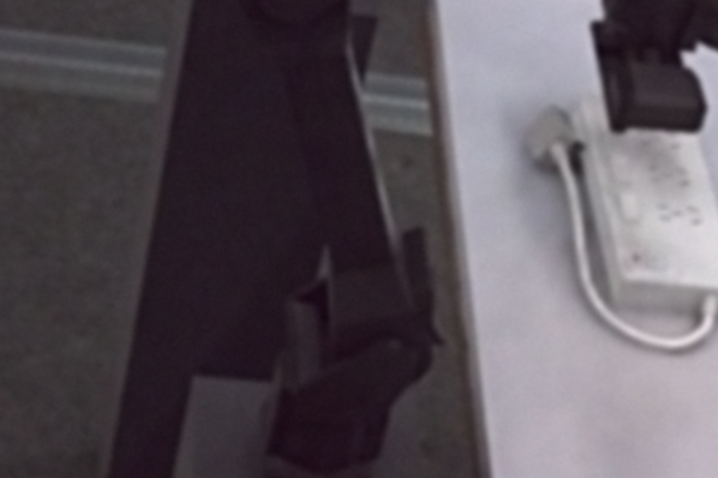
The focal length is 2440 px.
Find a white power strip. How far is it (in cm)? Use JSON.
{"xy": [674, 230], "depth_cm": 171.5}
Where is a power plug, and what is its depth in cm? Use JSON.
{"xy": [556, 136], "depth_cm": 175.4}
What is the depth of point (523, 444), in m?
1.54
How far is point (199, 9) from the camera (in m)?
1.84
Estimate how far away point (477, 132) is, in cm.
178.5
